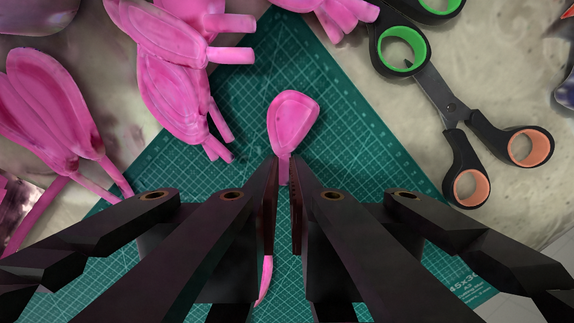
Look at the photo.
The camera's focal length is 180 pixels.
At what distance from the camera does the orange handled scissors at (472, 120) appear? About 124 mm
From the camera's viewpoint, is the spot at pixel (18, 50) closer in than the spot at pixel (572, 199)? Yes
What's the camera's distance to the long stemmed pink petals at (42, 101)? About 115 mm
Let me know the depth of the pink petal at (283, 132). About 116 mm
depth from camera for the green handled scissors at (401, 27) About 107 mm
